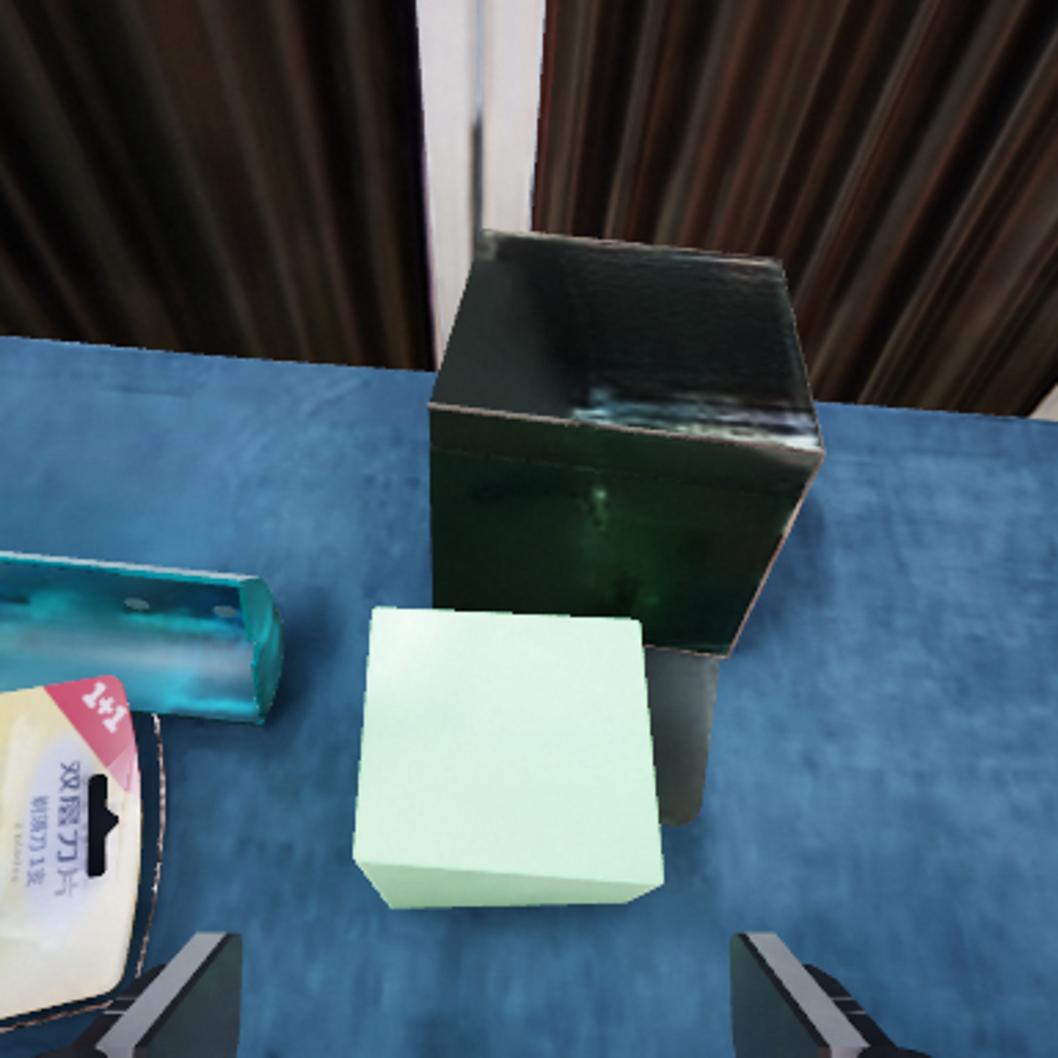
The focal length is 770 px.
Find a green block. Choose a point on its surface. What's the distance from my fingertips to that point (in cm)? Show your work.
Where the fingertips would meet: pixel (486, 973), depth ≈ 13.9 cm
Green block: pixel (544, 756), depth ≈ 17.7 cm
Forward = object depth - fingertip depth = 17.7 - 13.9 = 3.8 cm
Right of the fingertips ≈ 1.3 cm
Down from the fingertips ≈ -2.8 cm
Straight-line distance = √(forward² + right² + down²) = √(3.8² + 1.3² + (-2.8)²) = 4.9 cm
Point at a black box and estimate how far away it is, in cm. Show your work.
Location: (599, 356)
Edges: (430, 451), (776, 559)
Size in the image = √((776 - 430)² + (559 - 451)²) = 362 px
Real size ≈ 10.8 cm
Depth = focal length × real size / size in the image = 770 × 10.8 / 362 = 23.0 cm
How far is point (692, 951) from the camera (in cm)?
21.9
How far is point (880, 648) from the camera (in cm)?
27.4
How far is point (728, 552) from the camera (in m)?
0.23
